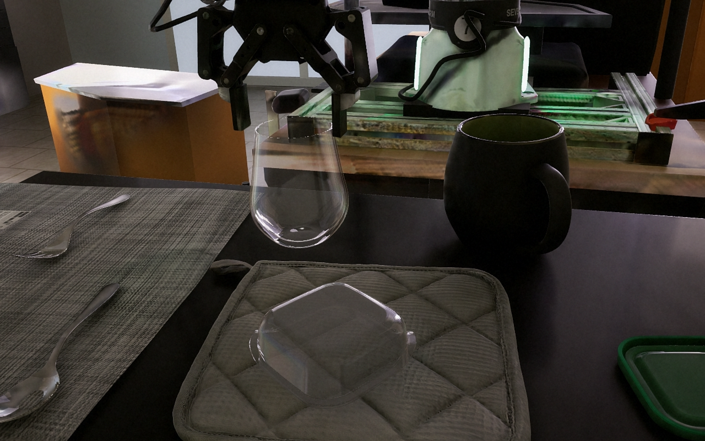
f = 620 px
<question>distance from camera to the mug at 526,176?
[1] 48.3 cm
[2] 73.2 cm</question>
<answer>[1] 48.3 cm</answer>
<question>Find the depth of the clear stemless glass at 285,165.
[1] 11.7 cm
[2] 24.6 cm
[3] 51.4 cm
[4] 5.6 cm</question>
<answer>[3] 51.4 cm</answer>
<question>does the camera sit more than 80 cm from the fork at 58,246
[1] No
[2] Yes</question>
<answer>[1] No</answer>
